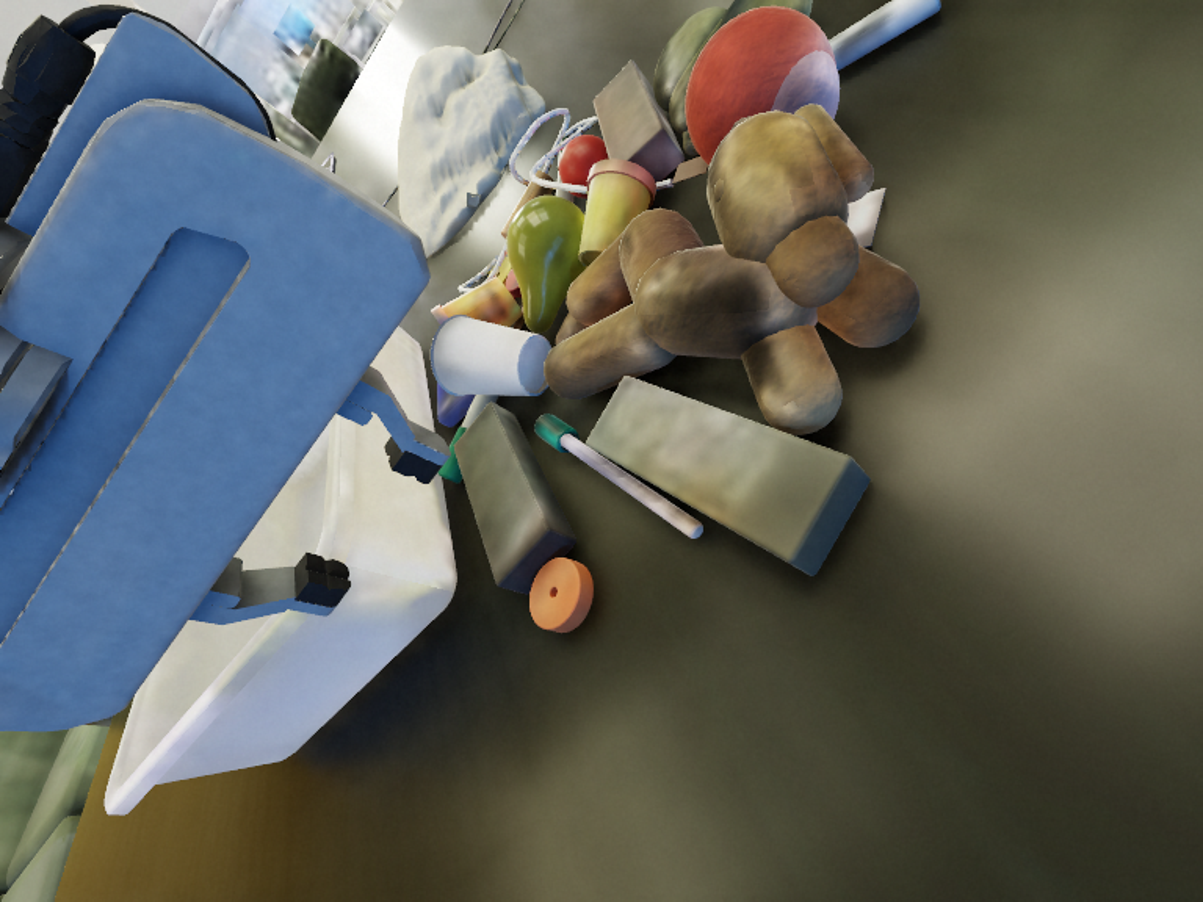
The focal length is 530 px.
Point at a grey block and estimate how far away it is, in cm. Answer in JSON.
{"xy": [782, 503], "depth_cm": 19.1}
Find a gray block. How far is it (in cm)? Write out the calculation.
Pixel: (520, 498)
Edge pixels: (474, 515), (546, 479)
Size in pixels = sqrt((546 - 474)^2 + (515 - 479)^2) = 80 px
Real size: about 4.9 cm
Distance = focal length * real size / size in pixels = 530 * 4.9 / 80 = 32.5 cm
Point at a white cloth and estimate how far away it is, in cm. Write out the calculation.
Pixel: (448, 151)
Edge pixels: (399, 207), (504, 50)
Size in pixels = sqrt((504 - 399)^2 + (207 - 50)^2) = 189 px
Real size: about 21.2 cm
Distance = focal length * real size / size in pixels = 530 * 21.2 / 189 = 59.4 cm
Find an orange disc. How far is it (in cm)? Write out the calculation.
Pixel: (561, 588)
Edge pixels: (549, 630), (573, 560)
Size in pixels = sqrt((573 - 549)^2 + (630 - 560)^2) = 74 px
Real size: about 3.5 cm
Distance = focal length * real size / size in pixels = 530 * 3.5 / 74 = 25.1 cm
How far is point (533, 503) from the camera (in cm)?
28.7
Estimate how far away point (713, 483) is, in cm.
21.5
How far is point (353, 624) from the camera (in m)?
0.304
